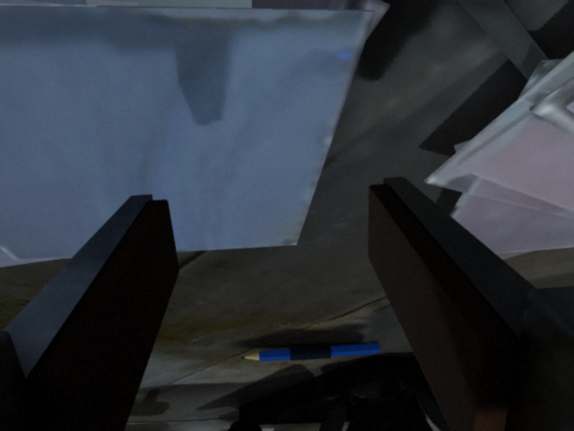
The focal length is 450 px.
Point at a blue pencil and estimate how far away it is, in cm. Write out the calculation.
Position in the image: (289, 352)
Opposite edges: (241, 357), (380, 347)
Apparent size = sqrt((380 - 241)^2 + (357 - 347)^2) = 139 px
True size ≈ 12.4 cm
Depth = focal length * true size / apparent size = 450 * 12.4 / 139 = 40.1 cm
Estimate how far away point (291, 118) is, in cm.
12.3
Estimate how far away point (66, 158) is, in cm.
12.8
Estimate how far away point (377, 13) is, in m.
0.112
